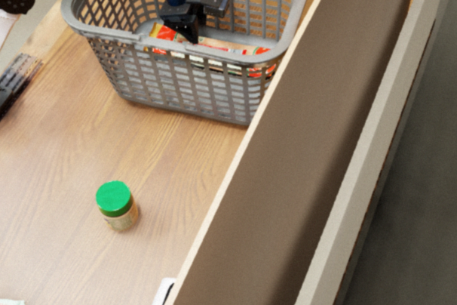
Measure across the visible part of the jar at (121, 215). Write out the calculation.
Real size ≈ 6.4 cm
Opposite edges: (105, 222), (137, 209)
Size in the image = √((137 − 105)² + (222 − 209)²) = 35 px
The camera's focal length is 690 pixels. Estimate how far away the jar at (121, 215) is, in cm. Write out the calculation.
Distance from the camera = focal length × real size ÷ size in the image = 690 × 6.4 ÷ 35 = 126.2 cm
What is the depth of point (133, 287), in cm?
124.2
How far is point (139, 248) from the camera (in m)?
1.285
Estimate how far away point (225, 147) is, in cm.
140.1
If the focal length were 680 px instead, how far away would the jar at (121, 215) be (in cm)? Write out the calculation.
Distance from the camera = focal length × real size ÷ size in the image = 680 × 6.4 ÷ 35 = 124.3 cm
